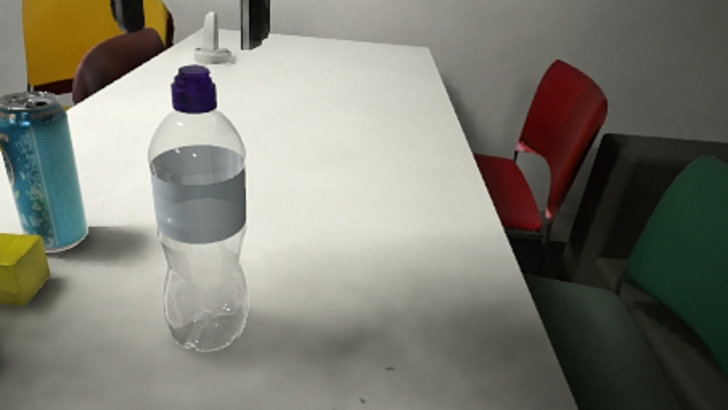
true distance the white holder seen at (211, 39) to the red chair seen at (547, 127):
0.97 meters
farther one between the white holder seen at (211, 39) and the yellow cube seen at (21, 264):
the white holder
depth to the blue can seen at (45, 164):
0.50 meters
